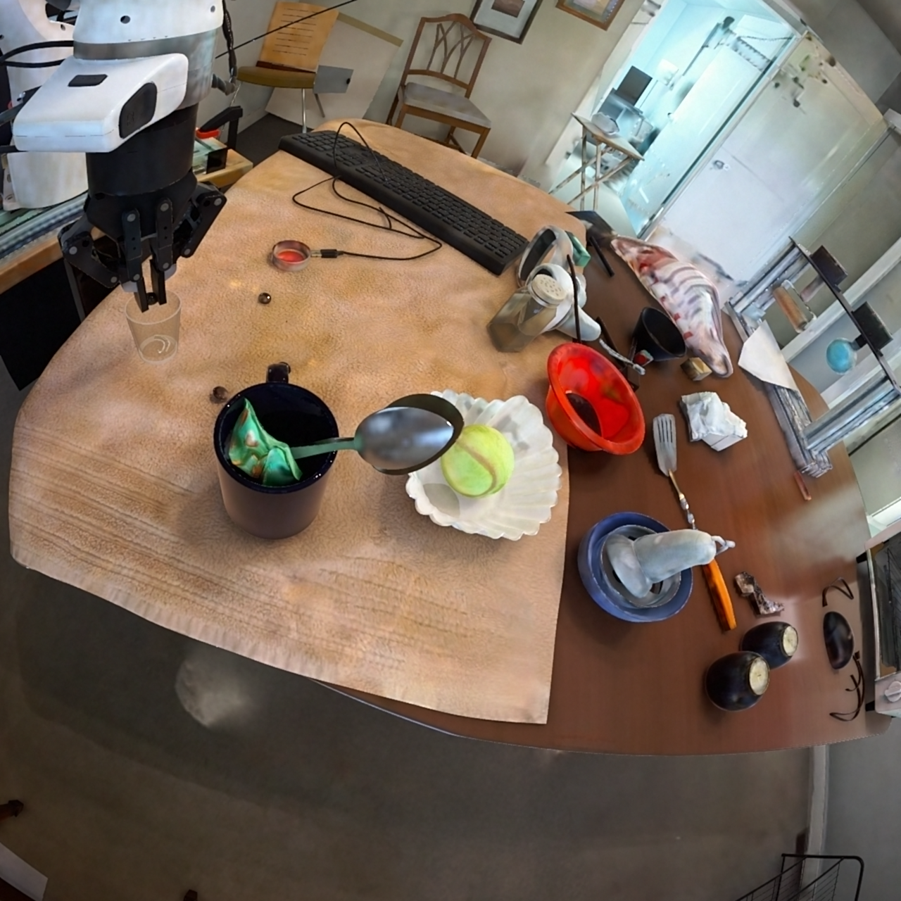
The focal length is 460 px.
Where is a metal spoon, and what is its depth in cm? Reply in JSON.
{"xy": [392, 436], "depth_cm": 23.5}
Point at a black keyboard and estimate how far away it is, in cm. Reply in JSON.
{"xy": [457, 229], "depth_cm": 60.0}
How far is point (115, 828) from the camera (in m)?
0.568
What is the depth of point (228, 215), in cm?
48.7
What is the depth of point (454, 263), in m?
0.584
